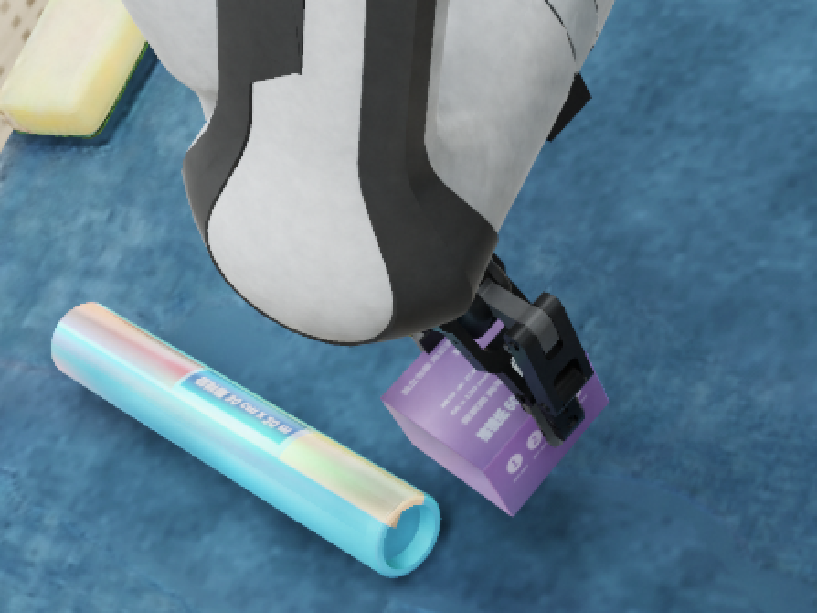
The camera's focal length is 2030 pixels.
[request] Could you tell me whether the blue cylindrical package would fit into a gap 2.2 centimeters wide? Return a boolean.
[reply] False
[request] The yellow sponge at (94, 74) and the blue cylindrical package: which is further from the camera?
[reply] yellow sponge
[request] Please compute the straight-line distance between the blue cylindrical package at (346, 480) and the yellow sponge at (94, 74). Use cm. Leave out the unit.
[reply] 42
